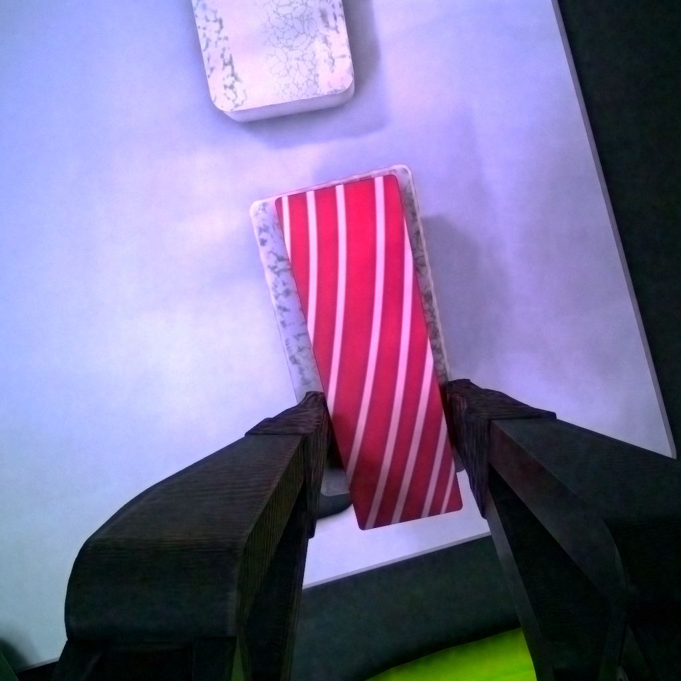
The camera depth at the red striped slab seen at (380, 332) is 5.3 inches.
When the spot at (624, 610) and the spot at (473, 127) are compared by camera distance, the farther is the spot at (473, 127).
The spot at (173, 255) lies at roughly 7.7 inches from the camera.
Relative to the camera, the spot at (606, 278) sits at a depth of 7.6 inches.
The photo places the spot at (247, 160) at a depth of 7.5 inches.
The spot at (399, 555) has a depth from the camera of 8.4 inches.
